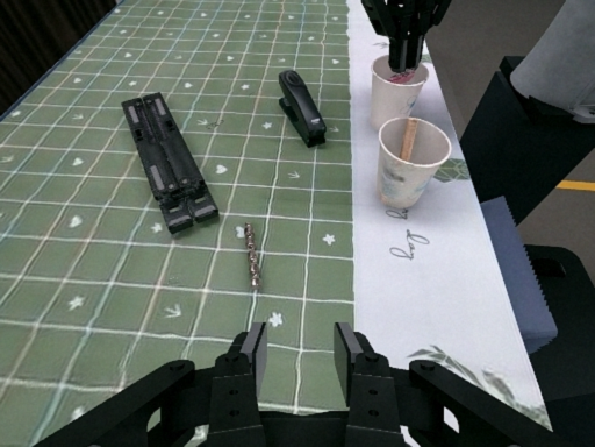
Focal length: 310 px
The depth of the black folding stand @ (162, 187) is 372 mm.
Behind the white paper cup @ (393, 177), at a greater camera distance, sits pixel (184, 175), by 52 mm.
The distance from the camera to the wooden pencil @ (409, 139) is 344 mm.
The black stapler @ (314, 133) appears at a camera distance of 419 mm.
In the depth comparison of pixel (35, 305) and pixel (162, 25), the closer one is pixel (35, 305).
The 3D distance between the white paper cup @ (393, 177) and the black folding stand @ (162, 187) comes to 267 mm.
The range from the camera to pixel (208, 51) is 601 mm.
